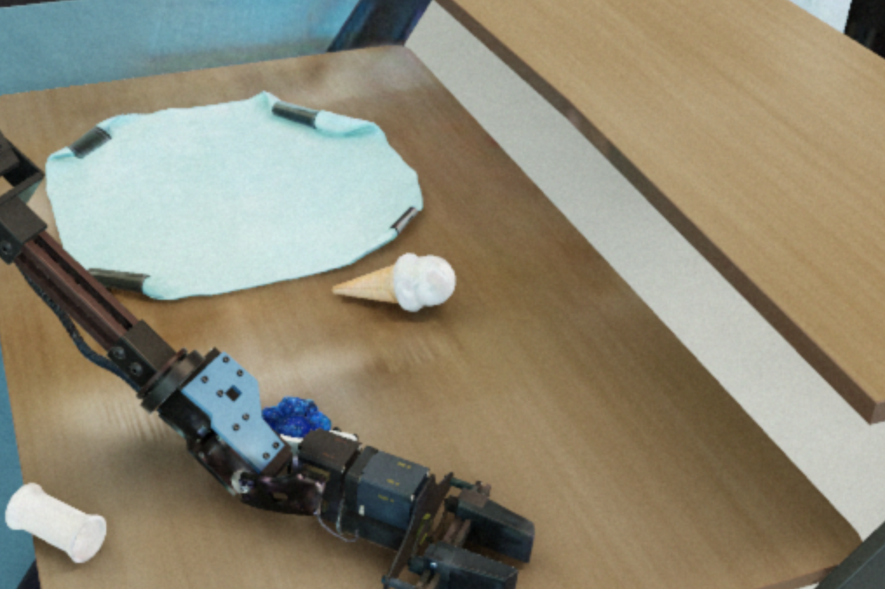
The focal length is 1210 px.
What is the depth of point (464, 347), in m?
0.883
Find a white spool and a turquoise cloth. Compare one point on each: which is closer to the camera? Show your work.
White spool: at (79, 532), depth ~ 69.4 cm
Turquoise cloth: at (154, 211), depth ~ 102.1 cm
Depths: 69.4 < 102.1
Answer: white spool
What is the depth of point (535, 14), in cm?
105.8
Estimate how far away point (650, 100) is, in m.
0.926
